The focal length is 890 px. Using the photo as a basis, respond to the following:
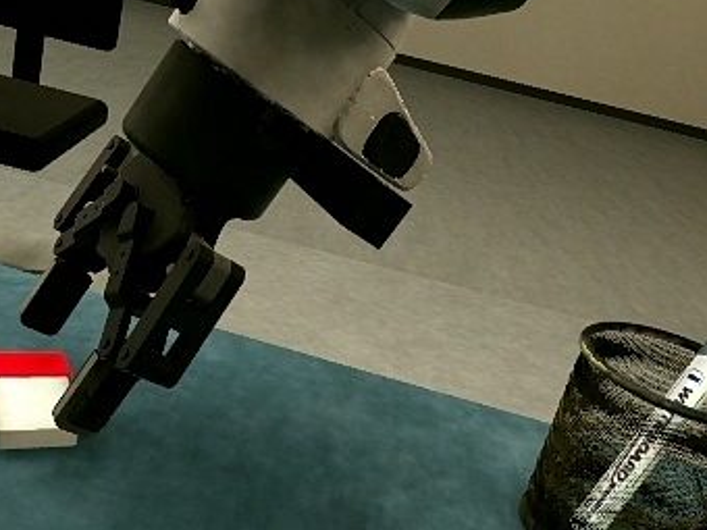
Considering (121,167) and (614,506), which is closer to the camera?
(614,506)

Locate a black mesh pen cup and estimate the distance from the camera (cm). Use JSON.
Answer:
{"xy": [545, 499], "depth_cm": 42.9}

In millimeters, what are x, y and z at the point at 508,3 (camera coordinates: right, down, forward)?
(49, -84, 299)

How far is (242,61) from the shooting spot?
0.348 meters

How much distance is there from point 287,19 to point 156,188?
0.095 metres

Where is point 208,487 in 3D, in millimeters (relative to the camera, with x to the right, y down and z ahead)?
(-66, 102, 401)

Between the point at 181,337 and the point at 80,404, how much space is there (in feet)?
0.176

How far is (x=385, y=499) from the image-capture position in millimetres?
431

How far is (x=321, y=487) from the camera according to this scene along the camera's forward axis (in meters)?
0.426

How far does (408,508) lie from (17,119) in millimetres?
1366

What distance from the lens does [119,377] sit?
14.28 inches

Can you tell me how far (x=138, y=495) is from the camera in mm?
381

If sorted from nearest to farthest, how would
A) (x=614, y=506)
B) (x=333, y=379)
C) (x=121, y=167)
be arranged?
(x=614, y=506) → (x=121, y=167) → (x=333, y=379)

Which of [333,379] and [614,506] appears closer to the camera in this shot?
[614,506]

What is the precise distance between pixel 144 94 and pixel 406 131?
115 millimetres

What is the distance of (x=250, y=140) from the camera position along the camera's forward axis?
362 millimetres

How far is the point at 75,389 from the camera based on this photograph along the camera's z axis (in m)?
0.364

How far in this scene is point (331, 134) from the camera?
0.382 metres
